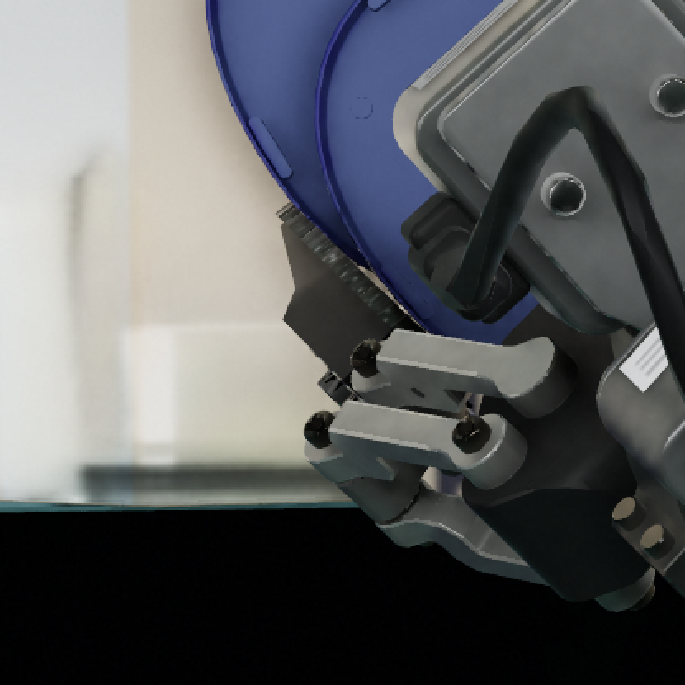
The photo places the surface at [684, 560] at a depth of 0.936 meters.
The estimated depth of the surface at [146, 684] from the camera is 1.827 meters.
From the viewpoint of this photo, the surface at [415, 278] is 1.062 meters away.
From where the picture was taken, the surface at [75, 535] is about 1.829 meters away.
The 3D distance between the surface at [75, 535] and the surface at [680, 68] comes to 0.930 meters.
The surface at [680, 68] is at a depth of 0.912 meters.
